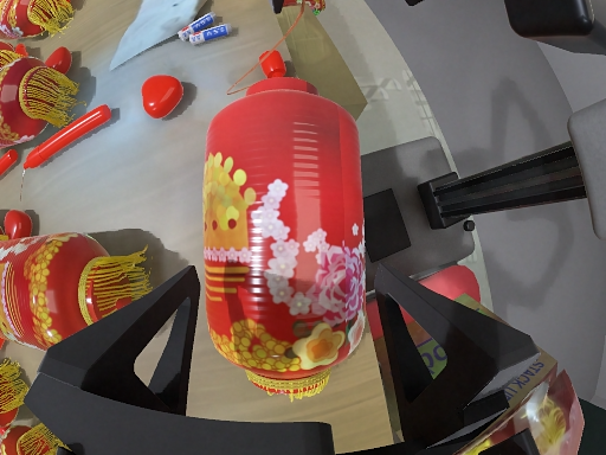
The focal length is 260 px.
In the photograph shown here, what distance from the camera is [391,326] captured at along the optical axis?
0.101m

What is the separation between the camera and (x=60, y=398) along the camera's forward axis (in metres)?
0.031

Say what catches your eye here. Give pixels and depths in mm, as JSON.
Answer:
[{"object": "blue white battery", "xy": [188, 30], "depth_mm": 220}, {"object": "red handle", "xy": [47, 149], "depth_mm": 195}, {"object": "red lantern", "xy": [274, 154], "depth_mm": 126}]

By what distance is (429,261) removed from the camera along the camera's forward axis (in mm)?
812

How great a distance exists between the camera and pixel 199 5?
226mm

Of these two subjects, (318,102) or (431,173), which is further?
(431,173)

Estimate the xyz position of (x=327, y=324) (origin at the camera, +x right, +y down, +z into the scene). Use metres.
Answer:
(0.012, 0.049, 0.129)

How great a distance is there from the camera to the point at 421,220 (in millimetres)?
816

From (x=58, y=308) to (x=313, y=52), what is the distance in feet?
3.022

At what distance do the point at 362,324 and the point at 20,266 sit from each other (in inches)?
10.03

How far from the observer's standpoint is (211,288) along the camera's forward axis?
0.141 meters

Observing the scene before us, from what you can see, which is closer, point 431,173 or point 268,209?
point 268,209

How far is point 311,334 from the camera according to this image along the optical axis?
125 millimetres

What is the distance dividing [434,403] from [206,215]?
14.4 cm

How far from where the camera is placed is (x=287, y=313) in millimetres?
123

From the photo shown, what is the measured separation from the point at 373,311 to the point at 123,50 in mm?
659

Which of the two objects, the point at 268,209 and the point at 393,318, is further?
the point at 268,209

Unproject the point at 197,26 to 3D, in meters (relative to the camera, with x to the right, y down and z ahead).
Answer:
(-0.121, -0.228, 0.223)
